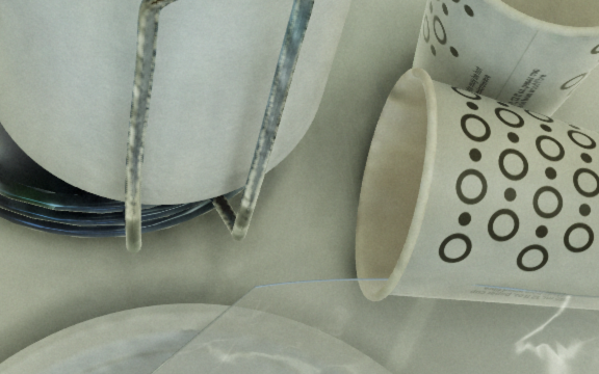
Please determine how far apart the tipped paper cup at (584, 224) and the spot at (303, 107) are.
4.3 in
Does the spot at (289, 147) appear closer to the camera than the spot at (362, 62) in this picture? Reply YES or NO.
YES
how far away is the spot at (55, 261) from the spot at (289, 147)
4.1 in
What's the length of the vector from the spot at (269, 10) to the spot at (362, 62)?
7.5 in
